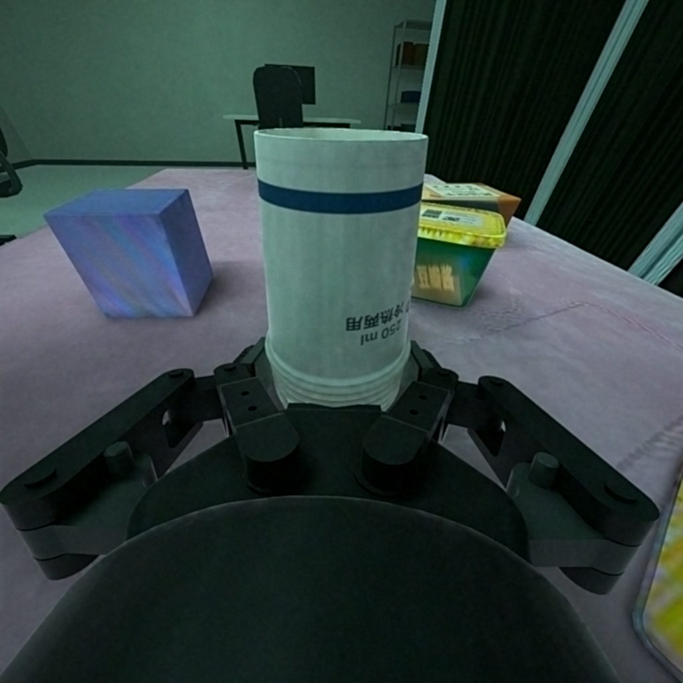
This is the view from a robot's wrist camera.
Measure the white paper cup near [363, 267] to the point at [267, 241], straight line. Give it in millimeters. Use a full sentence.
The distance from the white paper cup near [363, 267] to the point at [267, 241] is 35 mm.

Which one is closer up, the white paper cup near [363, 267] or the blue cube near [139, 259]? Use a full sentence.
The white paper cup near [363, 267] and the blue cube near [139, 259] differ in depth, and the closer of them is the white paper cup.

Distance, the blue cube near [139, 259] to the point at [365, 153] in millimeters? Use a full sentence.
Between the blue cube near [139, 259] and the point at [365, 153], the distance is 186 mm.

Compute the depth of the point at [351, 337] in camera coordinates. Give it in millimeters. Use a full sentence.
The range from the camera to the point at [351, 337] is 98 mm.

does the point at [135, 239] exceed 330 mm in distance from the camera
No.

Estimate the distance between the camera and the point at [365, 153]. Give it in millimeters. Use a full sentence.
From the lens, the point at [365, 153] is about 66 mm away.

